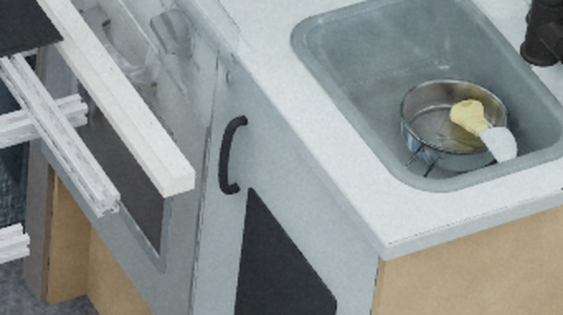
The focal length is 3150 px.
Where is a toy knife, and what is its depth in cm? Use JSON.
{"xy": [459, 114], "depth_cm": 279.8}
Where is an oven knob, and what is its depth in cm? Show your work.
Position in the image: (175, 32)
Edge pixels: (162, 11), (182, 52)
Size in pixels = √((182 - 162)² + (52 - 11)²) = 46 px
Real size ≈ 4.2 cm
Distance = focal length × real size / size in pixels = 3150 × 4.2 / 46 = 287.6 cm
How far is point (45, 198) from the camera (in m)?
3.321
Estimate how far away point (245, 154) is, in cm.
282.8
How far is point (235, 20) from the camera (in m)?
2.810
